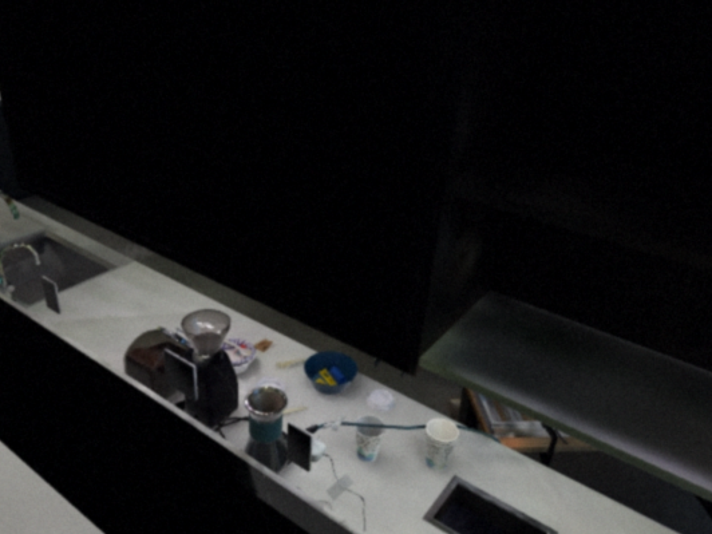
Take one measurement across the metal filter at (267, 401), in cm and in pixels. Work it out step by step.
Actual span ~ 10.8 cm
Edge pixels: (244, 401), (286, 401)
Span in pixels = 286 - 244 = 42 px
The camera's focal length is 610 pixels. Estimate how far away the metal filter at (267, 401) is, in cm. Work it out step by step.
Depth = focal length * actual span / span in pixels = 610 * 10.8 / 42 = 156.9 cm
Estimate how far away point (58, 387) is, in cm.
220.7
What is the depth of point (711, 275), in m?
1.056
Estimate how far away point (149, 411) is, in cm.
183.3
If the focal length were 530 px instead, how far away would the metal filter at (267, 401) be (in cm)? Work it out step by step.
Depth = focal length * actual span / span in pixels = 530 * 10.8 / 42 = 136.3 cm
